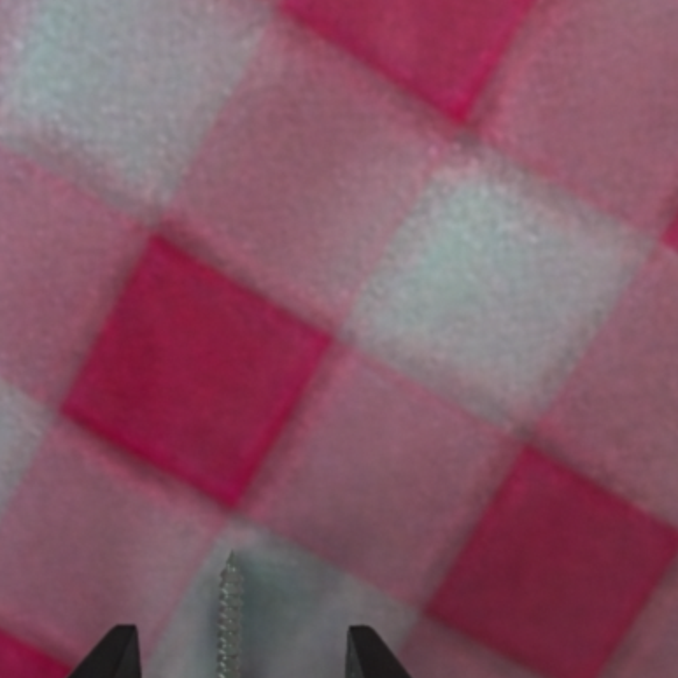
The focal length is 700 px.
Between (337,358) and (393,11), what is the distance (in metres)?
0.05

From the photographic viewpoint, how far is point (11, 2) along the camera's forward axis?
91 millimetres

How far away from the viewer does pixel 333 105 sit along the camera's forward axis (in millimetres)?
97

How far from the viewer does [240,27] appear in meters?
0.09

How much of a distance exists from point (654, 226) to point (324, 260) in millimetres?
47

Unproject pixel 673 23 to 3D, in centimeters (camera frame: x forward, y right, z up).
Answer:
(10.1, 4.5, 4.3)

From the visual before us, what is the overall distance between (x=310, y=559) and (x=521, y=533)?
1.25 inches

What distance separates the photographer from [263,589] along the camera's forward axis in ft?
0.34

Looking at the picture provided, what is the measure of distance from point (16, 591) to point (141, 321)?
0.04m

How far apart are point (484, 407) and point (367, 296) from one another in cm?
2.4

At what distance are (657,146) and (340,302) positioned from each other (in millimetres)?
49

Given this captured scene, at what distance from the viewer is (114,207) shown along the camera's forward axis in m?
0.09

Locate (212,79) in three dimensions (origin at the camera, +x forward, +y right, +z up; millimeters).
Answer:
(94, -18, 35)

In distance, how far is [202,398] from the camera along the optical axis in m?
0.10

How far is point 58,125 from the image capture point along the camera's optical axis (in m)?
0.09

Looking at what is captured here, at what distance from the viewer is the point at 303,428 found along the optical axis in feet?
0.34

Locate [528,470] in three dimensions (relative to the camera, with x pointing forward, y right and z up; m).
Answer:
(0.107, 0.027, -0.019)

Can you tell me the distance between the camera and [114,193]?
94mm
